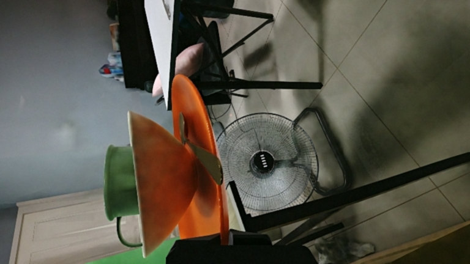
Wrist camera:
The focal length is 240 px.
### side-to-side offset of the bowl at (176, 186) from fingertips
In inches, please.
2.1 in to the left

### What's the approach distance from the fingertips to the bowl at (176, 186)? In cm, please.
roughly 5.2 cm

